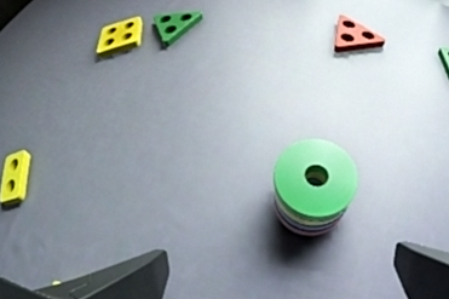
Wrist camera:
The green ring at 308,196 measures 43 mm across.
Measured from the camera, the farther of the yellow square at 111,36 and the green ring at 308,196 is the yellow square.
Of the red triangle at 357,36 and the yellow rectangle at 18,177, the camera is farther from the red triangle.
